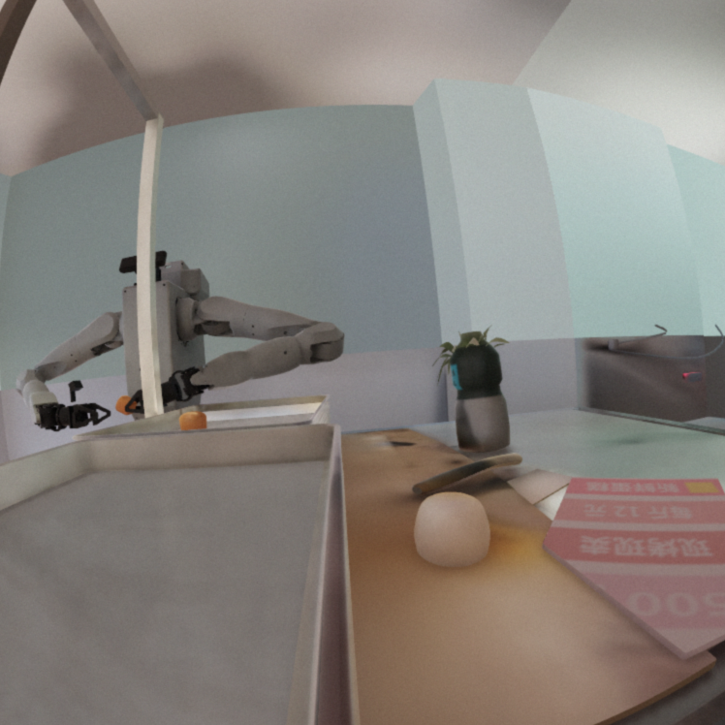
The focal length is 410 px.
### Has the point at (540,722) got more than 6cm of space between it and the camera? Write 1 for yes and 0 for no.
1

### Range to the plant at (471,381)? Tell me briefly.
It's roughly 78.1cm from the lens.

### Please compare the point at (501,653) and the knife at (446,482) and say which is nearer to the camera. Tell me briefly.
Should be the point at (501,653).

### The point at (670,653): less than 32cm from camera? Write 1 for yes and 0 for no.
1

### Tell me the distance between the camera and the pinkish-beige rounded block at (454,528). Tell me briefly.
I'd say 32.3cm.

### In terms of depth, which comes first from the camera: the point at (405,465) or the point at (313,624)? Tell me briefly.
The point at (313,624), I think.

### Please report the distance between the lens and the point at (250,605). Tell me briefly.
The camera is 17.7cm from the point at (250,605).

